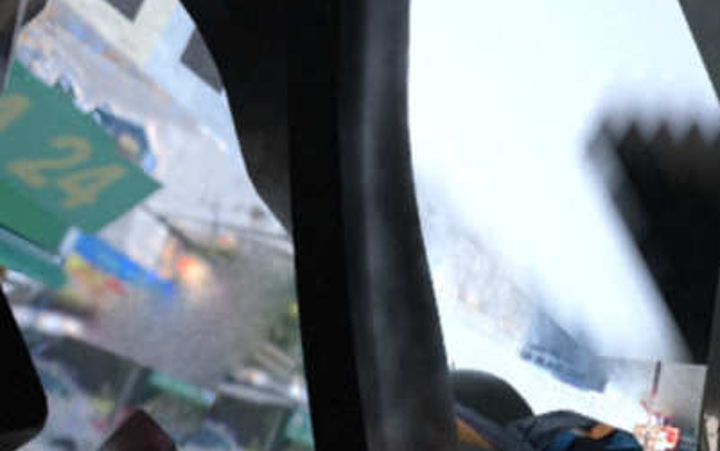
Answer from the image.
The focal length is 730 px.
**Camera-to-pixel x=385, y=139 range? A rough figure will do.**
The camera is 11 centimeters from pixel x=385, y=139.

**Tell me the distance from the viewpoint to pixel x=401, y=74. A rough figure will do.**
Roughly 12 centimeters from the viewpoint.

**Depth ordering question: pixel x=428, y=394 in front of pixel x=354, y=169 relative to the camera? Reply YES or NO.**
NO

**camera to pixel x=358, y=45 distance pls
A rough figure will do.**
It's about 9 centimeters away.

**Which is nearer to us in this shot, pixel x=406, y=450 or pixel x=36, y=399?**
Looks like pixel x=406, y=450.

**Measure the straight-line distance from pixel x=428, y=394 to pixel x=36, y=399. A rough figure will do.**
19 centimeters or so.

